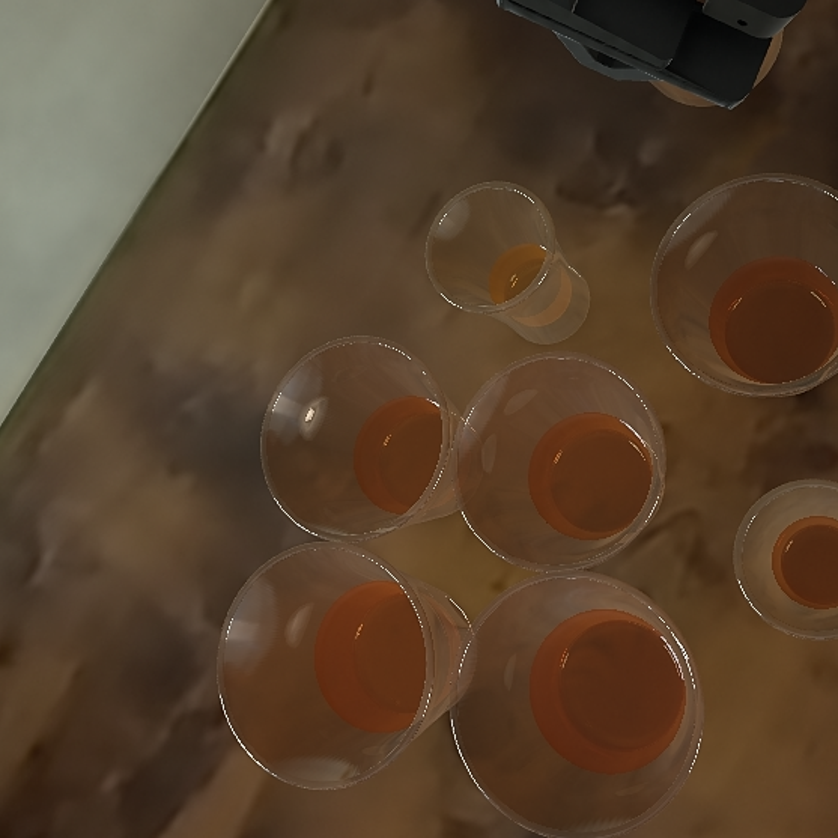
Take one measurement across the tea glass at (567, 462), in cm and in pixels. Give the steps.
Physical size ≈ 6.8 cm
Opposite edges: (451, 462), (666, 462)
Apparent size = 666 − 451 = 215 px
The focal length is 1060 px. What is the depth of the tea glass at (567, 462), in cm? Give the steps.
Distance from the camera = focal length × physical size / apparent size = 1060 × 6.8 / 215 = 33.5 cm
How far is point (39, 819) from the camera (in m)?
0.441
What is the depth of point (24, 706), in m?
0.453
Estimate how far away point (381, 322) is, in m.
0.430
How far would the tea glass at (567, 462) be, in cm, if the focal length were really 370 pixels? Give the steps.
Distance from the camera = focal length × physical size / apparent size = 370 × 6.8 / 215 = 11.7 cm
